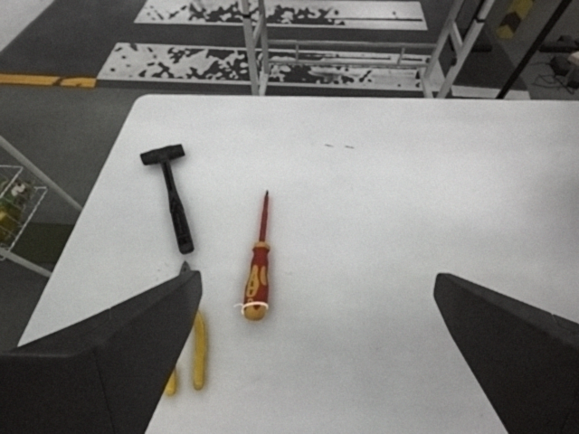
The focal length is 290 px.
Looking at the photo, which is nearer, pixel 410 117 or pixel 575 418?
pixel 575 418

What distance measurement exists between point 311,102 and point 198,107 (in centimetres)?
23.1

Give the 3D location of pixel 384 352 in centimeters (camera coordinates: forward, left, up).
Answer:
(35.0, -11.5, -16.4)

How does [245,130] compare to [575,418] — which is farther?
[245,130]

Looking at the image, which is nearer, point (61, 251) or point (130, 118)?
point (130, 118)

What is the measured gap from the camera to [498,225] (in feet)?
1.445

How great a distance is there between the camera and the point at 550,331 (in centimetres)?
6.4

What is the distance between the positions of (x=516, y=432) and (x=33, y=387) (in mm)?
104

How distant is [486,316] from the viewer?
80mm

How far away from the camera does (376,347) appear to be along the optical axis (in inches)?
13.90

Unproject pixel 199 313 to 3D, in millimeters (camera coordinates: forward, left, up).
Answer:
(365, 114, -122)

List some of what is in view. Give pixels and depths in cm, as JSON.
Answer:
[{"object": "black hammer", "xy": [179, 214], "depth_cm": 43.8}]

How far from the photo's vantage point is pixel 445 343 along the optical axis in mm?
355

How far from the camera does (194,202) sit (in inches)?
18.35

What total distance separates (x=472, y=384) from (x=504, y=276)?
15.6 cm

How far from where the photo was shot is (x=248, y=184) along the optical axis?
1.589 feet

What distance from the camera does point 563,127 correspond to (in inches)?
21.71

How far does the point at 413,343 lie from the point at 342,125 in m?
0.393
